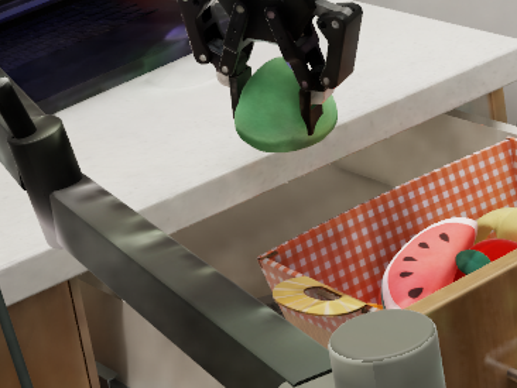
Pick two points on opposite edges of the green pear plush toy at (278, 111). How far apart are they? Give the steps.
True span ≈ 6.7 cm
Opposite edges: (246, 86), (319, 142)
Apparent span = sqrt((319 - 246)^2 + (142 - 86)^2) = 92 px
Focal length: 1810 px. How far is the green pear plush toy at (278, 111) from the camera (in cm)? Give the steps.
Depth = focal length * true span / apparent span = 1810 * 6.7 / 92 = 131.8 cm
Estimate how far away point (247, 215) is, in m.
1.691
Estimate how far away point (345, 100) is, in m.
1.488
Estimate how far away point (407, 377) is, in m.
0.451
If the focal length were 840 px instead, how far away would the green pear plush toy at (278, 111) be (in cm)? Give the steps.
Depth = focal length * true span / apparent span = 840 * 6.7 / 92 = 61.2 cm
